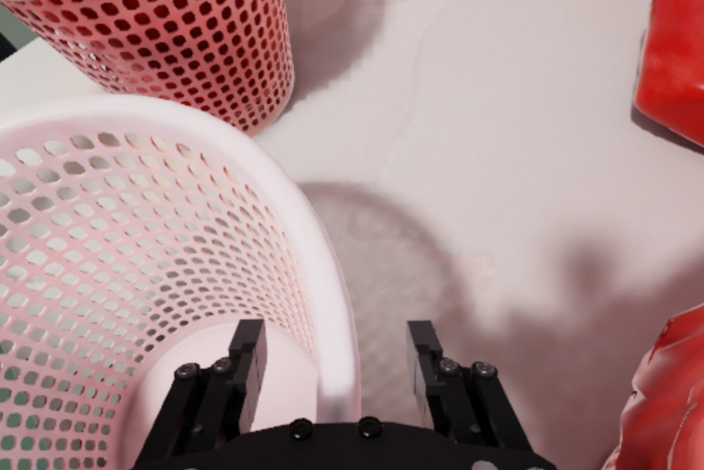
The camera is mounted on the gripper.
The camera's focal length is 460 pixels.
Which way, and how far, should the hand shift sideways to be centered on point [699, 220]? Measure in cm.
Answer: About 33 centimeters to the right.
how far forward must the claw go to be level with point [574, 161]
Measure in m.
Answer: Point [574, 161]: 0.32 meters.
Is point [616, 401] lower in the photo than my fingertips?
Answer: Yes.
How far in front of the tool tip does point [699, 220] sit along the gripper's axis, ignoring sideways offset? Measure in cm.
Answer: I'd say 26 centimeters.
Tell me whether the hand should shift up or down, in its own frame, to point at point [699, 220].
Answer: The gripper should go down.
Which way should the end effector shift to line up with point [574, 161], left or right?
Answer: Right!
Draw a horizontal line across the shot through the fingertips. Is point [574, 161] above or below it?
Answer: Point [574, 161] appears above the fingertips in the shot.
